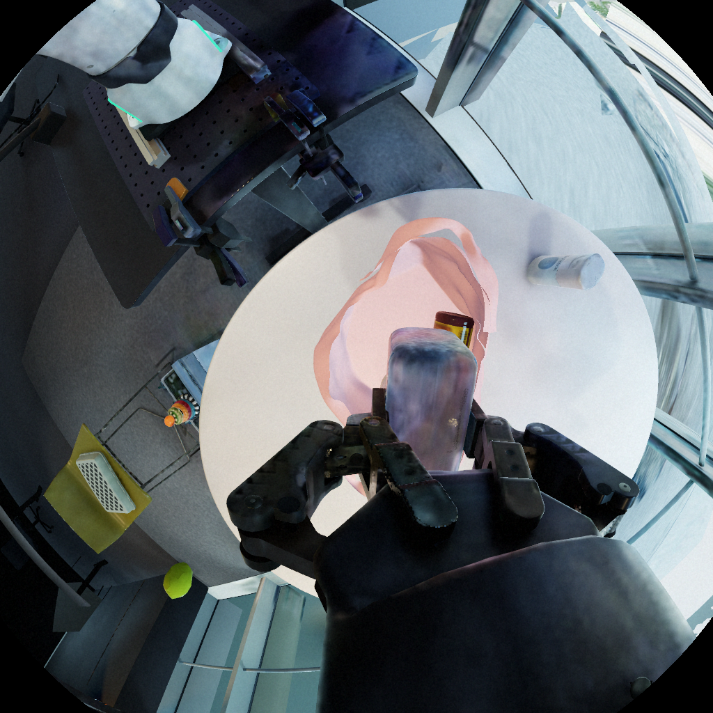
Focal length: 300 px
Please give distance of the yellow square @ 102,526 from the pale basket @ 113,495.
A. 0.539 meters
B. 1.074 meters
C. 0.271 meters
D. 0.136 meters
C.
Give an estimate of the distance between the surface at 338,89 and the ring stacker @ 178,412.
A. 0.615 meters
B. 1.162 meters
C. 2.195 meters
B.
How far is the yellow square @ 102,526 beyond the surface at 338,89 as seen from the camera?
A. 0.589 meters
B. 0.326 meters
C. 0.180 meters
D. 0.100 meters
A.
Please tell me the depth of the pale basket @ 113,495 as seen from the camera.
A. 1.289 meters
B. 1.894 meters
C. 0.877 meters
C.
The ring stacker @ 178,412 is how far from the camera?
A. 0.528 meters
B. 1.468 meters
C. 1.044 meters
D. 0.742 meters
C.
